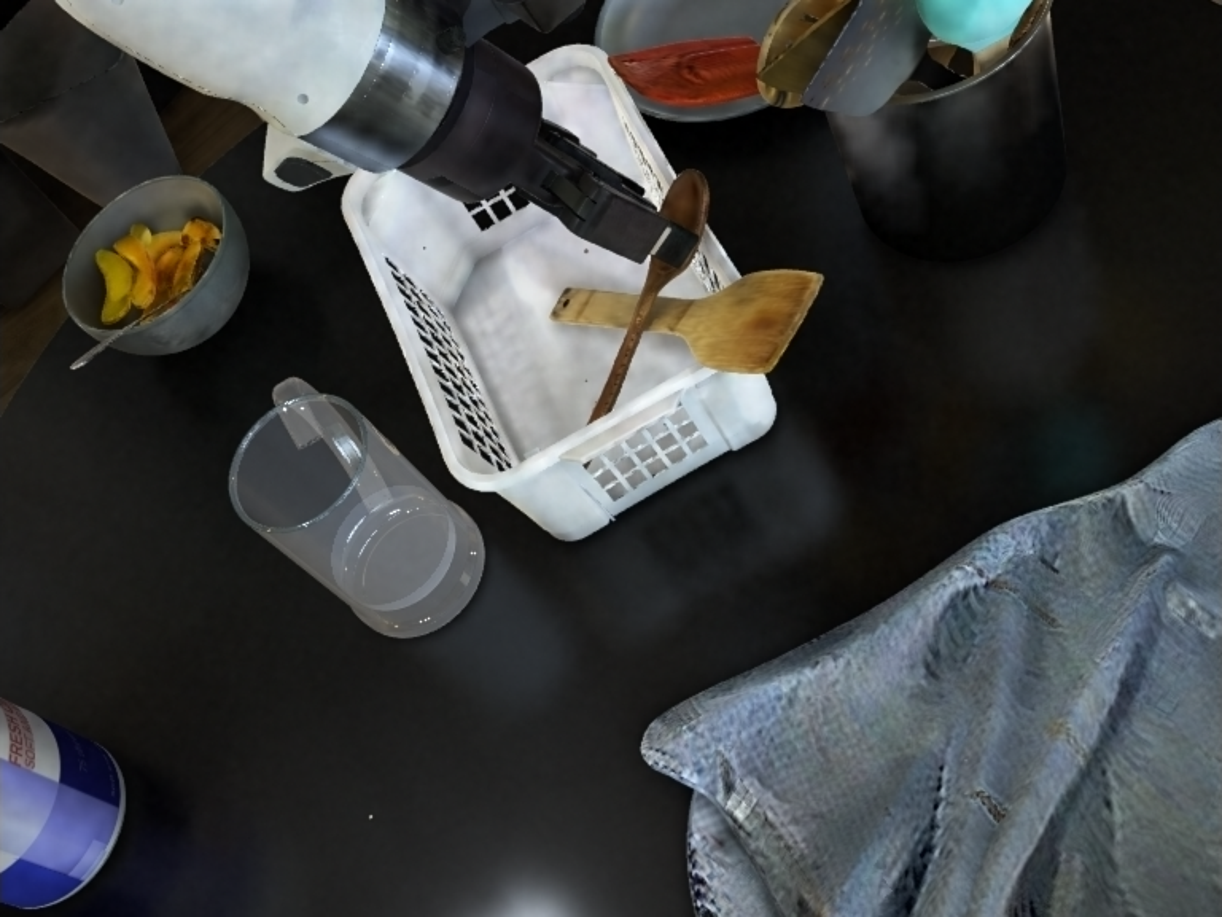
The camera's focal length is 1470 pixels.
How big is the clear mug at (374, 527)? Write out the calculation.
True size ≈ 16.9 cm
Endpoints: (253, 426), (466, 604)
Apparent size = sqrt((466 - 253)^2 + (604 - 426)^2) = 278 px
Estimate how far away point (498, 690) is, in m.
0.87
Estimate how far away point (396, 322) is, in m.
0.88
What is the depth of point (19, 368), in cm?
231.2
